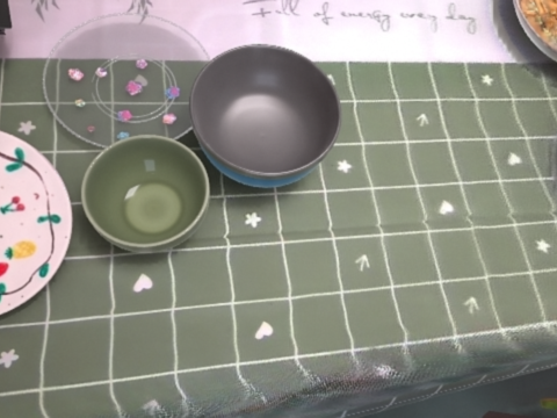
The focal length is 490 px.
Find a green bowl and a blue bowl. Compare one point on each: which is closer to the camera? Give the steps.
Green bowl: at (160, 213), depth ≈ 40.7 cm
Blue bowl: at (281, 114), depth ≈ 44.8 cm
Comparison: 40.7 < 44.8
Closer: green bowl
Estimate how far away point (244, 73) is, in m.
0.433
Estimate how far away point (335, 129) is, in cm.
39.9
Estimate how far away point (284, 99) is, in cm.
44.9
